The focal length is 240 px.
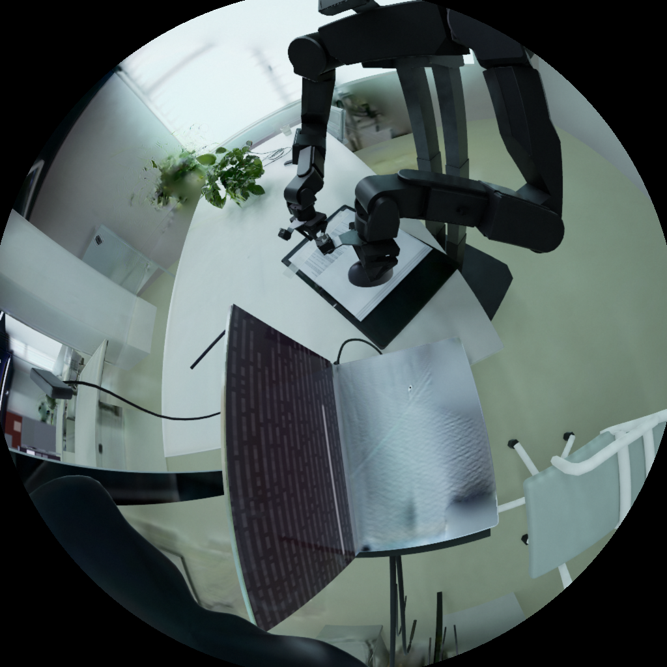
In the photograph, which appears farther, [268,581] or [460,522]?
[460,522]

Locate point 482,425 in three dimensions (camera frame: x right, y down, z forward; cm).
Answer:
(24.2, 15.0, 31.4)

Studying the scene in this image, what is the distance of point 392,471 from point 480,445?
0.150 metres

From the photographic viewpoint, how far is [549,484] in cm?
43.5

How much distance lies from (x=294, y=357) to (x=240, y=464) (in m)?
0.167

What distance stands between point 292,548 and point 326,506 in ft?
0.291

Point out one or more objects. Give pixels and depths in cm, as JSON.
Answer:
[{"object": "green plant", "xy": [241, 196], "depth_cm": 103.4}, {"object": "chair", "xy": [543, 486], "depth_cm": 44.2}, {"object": "laptop", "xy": [299, 524], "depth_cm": 20.5}]

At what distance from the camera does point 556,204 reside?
0.236 meters

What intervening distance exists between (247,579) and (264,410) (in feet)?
0.576

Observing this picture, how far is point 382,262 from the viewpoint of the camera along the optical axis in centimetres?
40.1

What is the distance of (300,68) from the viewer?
0.306 m

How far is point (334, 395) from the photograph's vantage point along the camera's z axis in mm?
393

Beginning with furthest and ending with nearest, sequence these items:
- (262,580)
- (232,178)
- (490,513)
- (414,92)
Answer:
(232,178) > (414,92) > (490,513) > (262,580)

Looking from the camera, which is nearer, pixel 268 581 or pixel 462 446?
pixel 268 581

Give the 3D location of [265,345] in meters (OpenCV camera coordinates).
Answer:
(-0.080, 0.014, 0.270)

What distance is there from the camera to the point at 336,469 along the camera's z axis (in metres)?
0.316

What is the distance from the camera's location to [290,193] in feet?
1.788

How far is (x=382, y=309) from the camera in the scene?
598 mm
